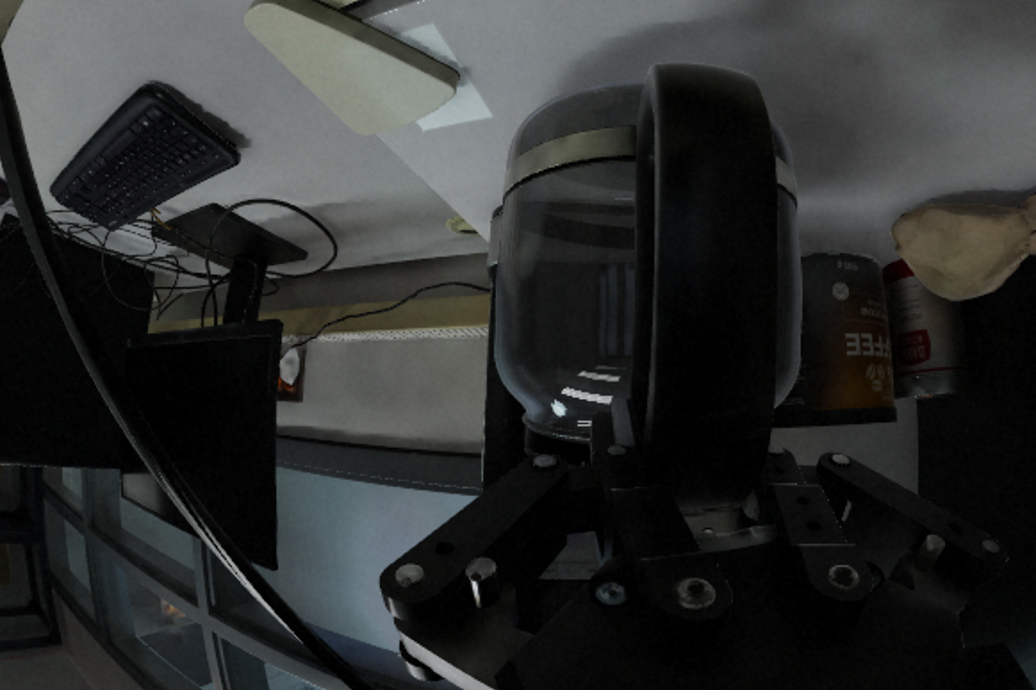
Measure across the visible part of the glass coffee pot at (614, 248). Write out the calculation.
Physical span ≈ 12.8 cm
Opposite edges: (495, 281), (802, 290)
Span in pixels = √((802 - 495)² + (290 - 281)²) = 307 px
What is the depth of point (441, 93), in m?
0.21
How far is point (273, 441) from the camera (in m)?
0.52
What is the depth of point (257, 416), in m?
0.52
